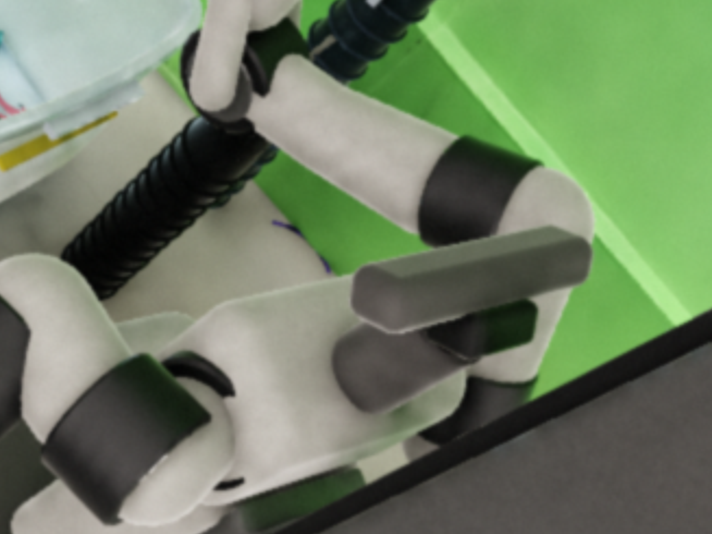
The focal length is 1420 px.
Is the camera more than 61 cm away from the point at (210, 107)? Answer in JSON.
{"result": true}
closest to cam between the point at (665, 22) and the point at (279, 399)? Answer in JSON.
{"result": "point at (279, 399)"}
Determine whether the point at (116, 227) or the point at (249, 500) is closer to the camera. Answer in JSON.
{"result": "point at (249, 500)"}
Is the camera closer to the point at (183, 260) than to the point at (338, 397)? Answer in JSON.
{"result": false}
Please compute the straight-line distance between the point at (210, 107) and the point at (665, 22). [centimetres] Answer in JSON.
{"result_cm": 60.4}
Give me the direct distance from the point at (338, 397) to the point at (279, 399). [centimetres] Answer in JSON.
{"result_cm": 4.6}
